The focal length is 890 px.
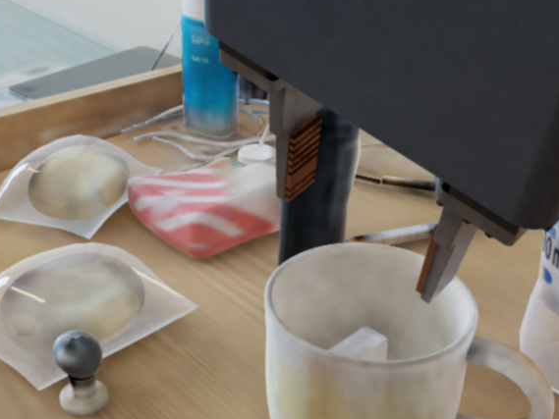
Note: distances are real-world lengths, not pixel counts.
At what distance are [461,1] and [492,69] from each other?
1.9 cm

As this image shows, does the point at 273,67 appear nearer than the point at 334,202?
Yes

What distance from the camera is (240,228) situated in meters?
0.552

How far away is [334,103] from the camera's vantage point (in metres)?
0.279

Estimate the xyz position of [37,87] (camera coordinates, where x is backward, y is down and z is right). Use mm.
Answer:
(-1002, -140, -278)

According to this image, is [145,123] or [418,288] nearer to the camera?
[418,288]

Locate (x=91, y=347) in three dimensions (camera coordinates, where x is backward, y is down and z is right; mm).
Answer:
(-413, 65, -88)

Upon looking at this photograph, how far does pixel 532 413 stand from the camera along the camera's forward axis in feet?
1.190

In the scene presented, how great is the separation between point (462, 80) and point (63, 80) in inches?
33.47

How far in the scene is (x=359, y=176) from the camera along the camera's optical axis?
0.639m

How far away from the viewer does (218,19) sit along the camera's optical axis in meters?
0.295

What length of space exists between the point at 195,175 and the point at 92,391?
0.202 metres

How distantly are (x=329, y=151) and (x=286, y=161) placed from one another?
0.100m

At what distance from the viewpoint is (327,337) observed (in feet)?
1.404

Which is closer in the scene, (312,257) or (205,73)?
(312,257)

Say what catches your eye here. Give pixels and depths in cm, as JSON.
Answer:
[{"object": "red striped packet", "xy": [207, 217], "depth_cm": 53.7}, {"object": "white mug", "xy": [376, 414], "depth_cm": 34.8}, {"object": "small knob", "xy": [87, 351], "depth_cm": 41.1}, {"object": "wrapped bun", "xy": [23, 300], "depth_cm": 43.9}]

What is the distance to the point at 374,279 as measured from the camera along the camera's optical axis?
414 mm

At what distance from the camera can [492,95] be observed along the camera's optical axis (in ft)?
0.765
